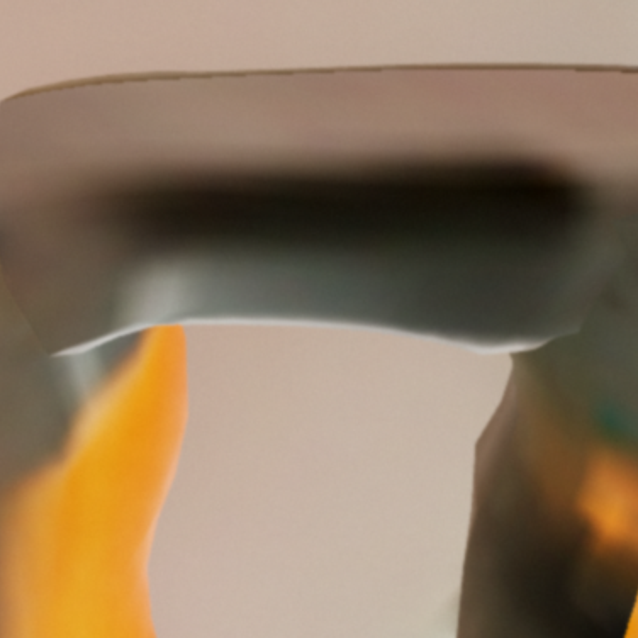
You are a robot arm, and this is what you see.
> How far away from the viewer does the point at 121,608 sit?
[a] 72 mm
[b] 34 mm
[a]
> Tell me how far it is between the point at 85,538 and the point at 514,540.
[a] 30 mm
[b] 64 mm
[a]
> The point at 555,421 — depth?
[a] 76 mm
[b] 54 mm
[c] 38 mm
[b]
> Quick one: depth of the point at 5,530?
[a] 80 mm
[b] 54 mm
[b]
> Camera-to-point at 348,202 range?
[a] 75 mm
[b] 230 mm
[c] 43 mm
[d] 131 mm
[c]
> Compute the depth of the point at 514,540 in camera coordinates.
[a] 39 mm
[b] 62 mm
[b]
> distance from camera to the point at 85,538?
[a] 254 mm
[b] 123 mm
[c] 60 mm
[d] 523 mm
[c]
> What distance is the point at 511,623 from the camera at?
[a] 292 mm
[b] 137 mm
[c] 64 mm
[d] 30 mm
[c]
